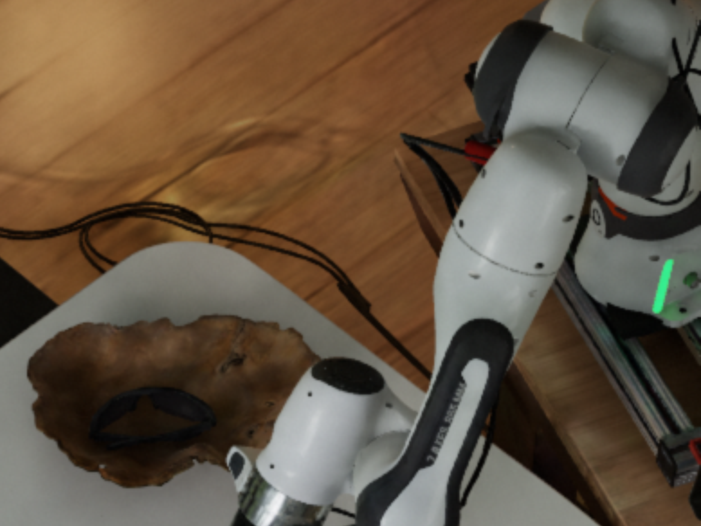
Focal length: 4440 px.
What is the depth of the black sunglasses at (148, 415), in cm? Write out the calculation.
Actual size ≈ 13.0 cm
Edge pixels: (90, 423), (210, 407)
Apparent size = √((210 - 90)² + (423 - 407)²) = 121 px
Depth = focal length × actual size / apparent size = 4440 × 13.0 / 121 = 477.0 cm
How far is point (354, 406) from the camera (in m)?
4.239
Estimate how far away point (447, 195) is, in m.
4.383
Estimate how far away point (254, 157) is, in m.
5.921
